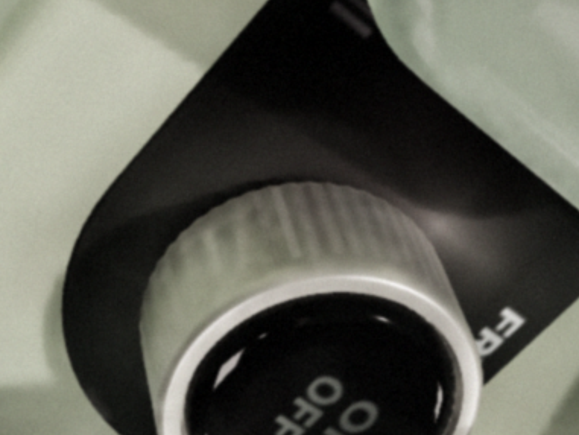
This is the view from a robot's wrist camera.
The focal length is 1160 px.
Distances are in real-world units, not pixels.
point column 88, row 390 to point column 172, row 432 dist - 0.021 metres
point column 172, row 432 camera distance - 0.109 metres
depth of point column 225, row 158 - 0.116 metres
